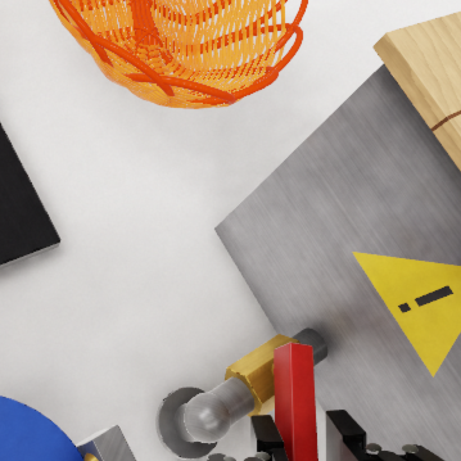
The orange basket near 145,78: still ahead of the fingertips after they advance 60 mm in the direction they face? No.
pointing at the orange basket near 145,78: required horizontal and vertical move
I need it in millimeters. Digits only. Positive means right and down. [-52, -126]
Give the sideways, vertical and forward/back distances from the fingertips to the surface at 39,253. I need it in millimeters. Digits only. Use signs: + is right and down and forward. [-94, -59, 35]
